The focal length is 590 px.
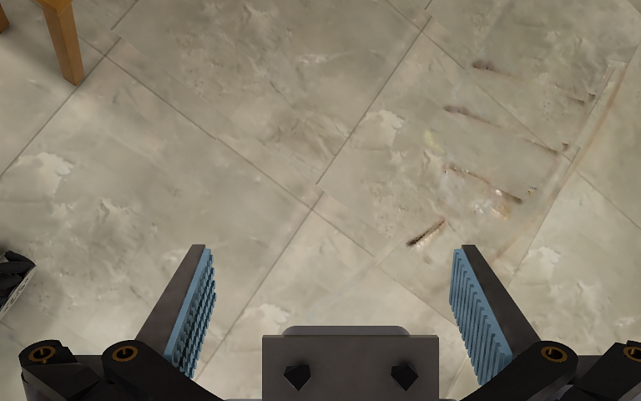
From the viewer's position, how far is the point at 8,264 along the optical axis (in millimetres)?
1122

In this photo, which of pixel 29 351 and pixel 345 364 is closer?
pixel 345 364

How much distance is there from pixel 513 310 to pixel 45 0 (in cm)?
90.3

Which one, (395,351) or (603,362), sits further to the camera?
(603,362)

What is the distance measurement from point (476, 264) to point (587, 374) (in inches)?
2.47

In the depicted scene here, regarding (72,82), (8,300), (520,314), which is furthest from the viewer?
(72,82)

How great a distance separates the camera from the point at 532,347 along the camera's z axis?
14.5cm

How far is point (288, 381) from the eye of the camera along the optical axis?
88 mm

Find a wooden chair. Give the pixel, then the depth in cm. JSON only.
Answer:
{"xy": [65, 38], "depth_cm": 103.0}

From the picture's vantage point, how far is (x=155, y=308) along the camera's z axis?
6.72 inches

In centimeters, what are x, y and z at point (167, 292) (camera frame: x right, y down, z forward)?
(-4.7, 2.8, 17.9)

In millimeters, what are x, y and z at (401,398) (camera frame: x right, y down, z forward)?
(12, 30, 89)

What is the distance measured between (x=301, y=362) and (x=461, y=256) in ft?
0.405

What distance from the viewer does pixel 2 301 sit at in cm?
109.8

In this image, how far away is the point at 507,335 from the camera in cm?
15.9

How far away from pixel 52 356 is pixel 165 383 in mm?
31

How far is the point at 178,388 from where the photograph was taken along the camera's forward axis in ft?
0.432

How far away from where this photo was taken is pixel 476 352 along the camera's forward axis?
0.177m
